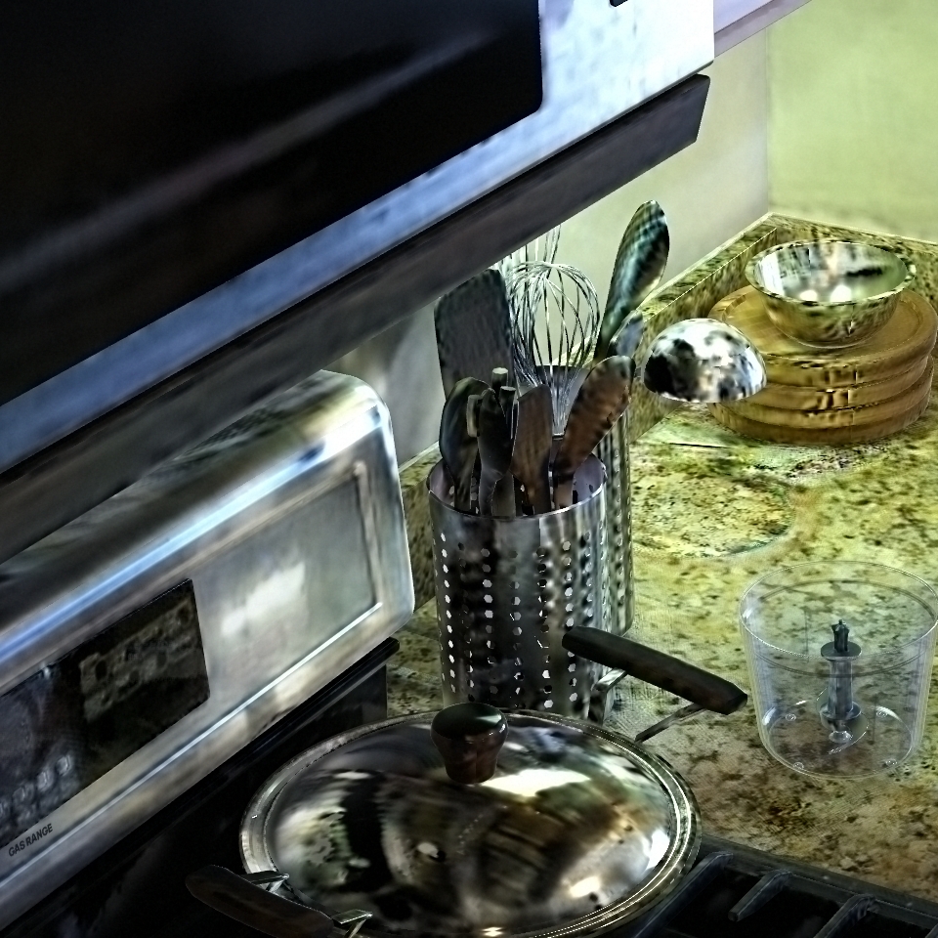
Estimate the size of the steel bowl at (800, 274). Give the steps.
Physical size ≈ 11.6 cm
Edge pixels: (759, 293), (901, 293)
Size in pixels = 901 - 759 = 142 px
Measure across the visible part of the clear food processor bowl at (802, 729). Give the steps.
Physical size ≈ 12.1 cm
Edge pixels: (748, 669), (931, 669)
Size in pixels = 931 - 748 = 183 px
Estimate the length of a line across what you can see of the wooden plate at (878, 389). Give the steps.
Physical size ≈ 13.9 cm
Edge pixels: (755, 403), (920, 376)
Size in pixels = √((920 - 755)² + (403 - 376)²) = 167 px
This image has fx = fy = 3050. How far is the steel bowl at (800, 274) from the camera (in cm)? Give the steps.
Depth = focal length × physical size / size in pixels = 3050 × 11.6 / 142 = 249.2 cm
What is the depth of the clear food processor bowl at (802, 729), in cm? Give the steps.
Depth = focal length × physical size / size in pixels = 3050 × 12.1 / 183 = 201.7 cm
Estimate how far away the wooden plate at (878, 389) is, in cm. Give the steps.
Depth = focal length × physical size / size in pixels = 3050 × 13.9 / 167 = 253.9 cm
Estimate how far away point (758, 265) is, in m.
2.50
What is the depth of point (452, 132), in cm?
149.0
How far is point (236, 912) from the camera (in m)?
1.68
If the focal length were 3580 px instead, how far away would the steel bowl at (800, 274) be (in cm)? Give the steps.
Depth = focal length × physical size / size in pixels = 3580 × 11.6 / 142 = 292.5 cm
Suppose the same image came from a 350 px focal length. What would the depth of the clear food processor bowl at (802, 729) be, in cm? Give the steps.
Depth = focal length × physical size / size in pixels = 350 × 12.1 / 183 = 23.1 cm
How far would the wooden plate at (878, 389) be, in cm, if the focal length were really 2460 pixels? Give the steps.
Depth = focal length × physical size / size in pixels = 2460 × 13.9 / 167 = 204.8 cm
